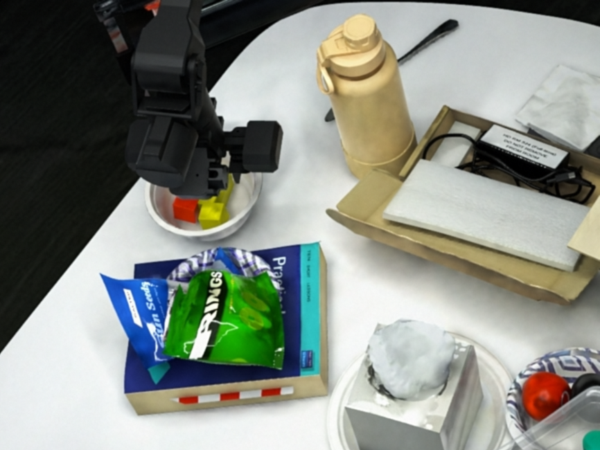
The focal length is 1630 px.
Between the green bag located at column 253, row 325 and the white tissue located at column 413, row 346, the distance is 0.2 m.
Measured across, the white tissue located at column 413, row 346 comes to 0.1 m.
